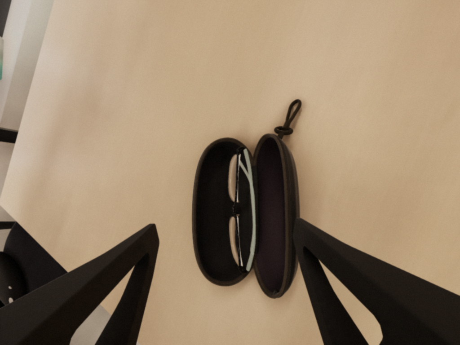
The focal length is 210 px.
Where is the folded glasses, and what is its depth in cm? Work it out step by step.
Position in the image: (233, 184)
Opposite edges: (232, 210), (255, 209)
Span in the image = sqrt((255 - 232)^2 + (210 - 209)^2) = 23 px
Actual span: about 2.6 cm
Depth = focal length * actual span / span in the image = 210 * 2.6 / 23 = 23.7 cm
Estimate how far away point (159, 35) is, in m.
0.337
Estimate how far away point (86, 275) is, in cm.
6.2
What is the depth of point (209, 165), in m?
0.250
